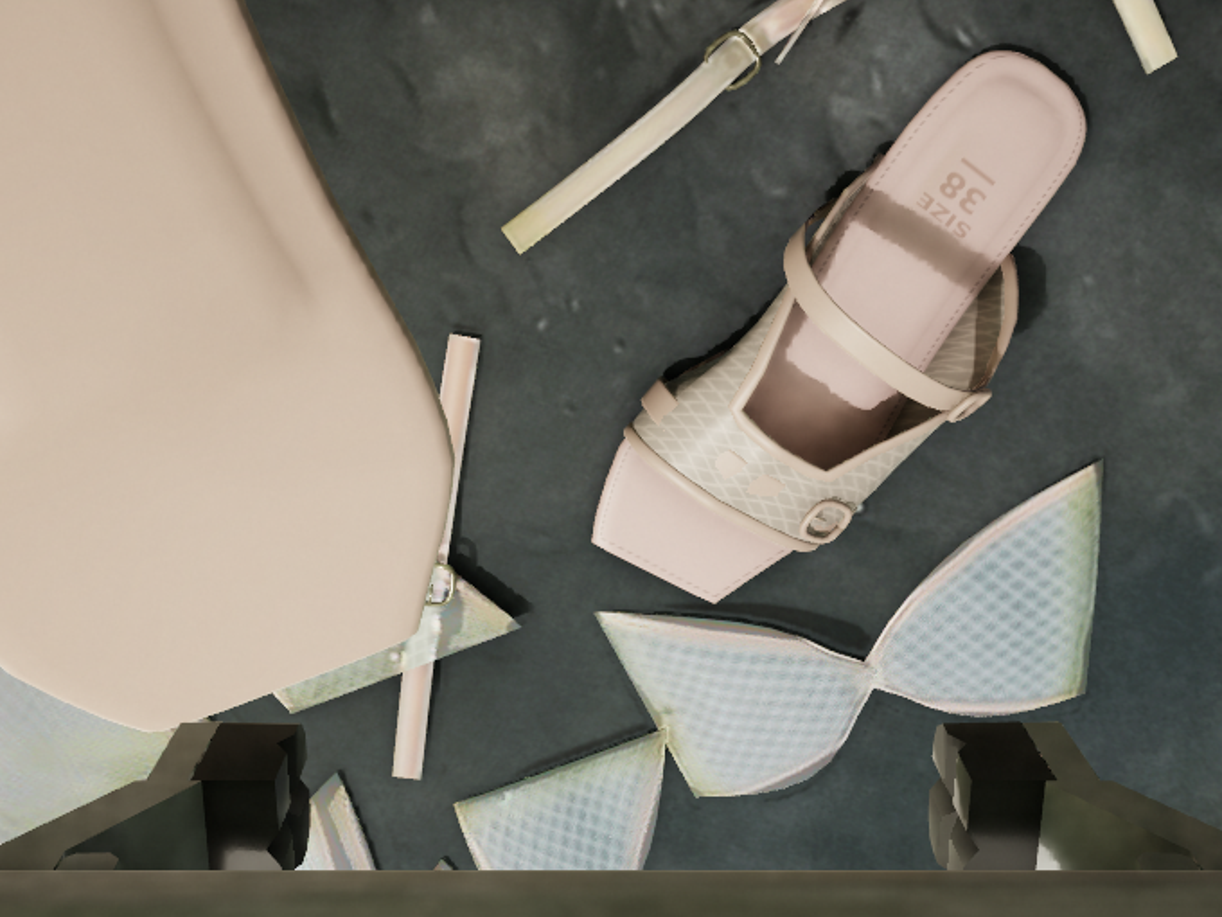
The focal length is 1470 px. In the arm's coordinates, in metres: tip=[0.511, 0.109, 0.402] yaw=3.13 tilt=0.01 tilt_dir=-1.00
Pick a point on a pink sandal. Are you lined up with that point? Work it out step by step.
Pink sandal: at (739, 473)
Spot straight below the gripper: (603, 259)
Offset right in the image ≈ 0.052 m
Offset up in the image ≈ -0.076 m
Image right, in the arm's axes = (cos(yaw), sin(yaw)) = (cos(3.13), sin(3.13)) = (-1.000, 0.012)
Image up, in the arm's axes = (-sin(yaw), cos(yaw)) = (-0.012, -1.000)
Move = offset right × image right + offset up × image up = 0.052 × (-1.000, 0.012) + (-0.076) × (-0.012, -1.000) = (-0.051, 0.077) m
New position = tip + move = (0.511, 0.109) + (-0.051, 0.077) = (0.460, 0.186) m
Length of the move = √((-0.051)² + 0.077²) = 0.092 m
Lined up (within 0.02 m)? 0.092 ≥ 0.02, so no
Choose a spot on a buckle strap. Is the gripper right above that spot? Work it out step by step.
Buckle strap: at (741, 40)
Spot straight below the gripper: (603, 259)
Offset right in the image ≈ 0.052 m
Offset up in the image ≈ 0.083 m
Image right, in the arm's axes = (cos(yaw), sin(yaw)) = (cos(3.13), sin(3.13)) = (-1.000, 0.012)
Image up, in the arm's axes = (-sin(yaw), cos(yaw)) = (-0.012, -1.000)
Move = offset right × image right + offset up × image up = 0.052 × (-1.000, 0.012) + 0.083 × (-0.012, -1.000) = (-0.053, -0.082) m
New position = tip + move = (0.511, 0.109) + (-0.053, -0.082) = (0.458, 0.027) m
Length of the move = √((-0.053)² + (-0.082)²) = 0.098 m
Lined up (within 0.02 m)? 0.098 ≥ 0.02, so no
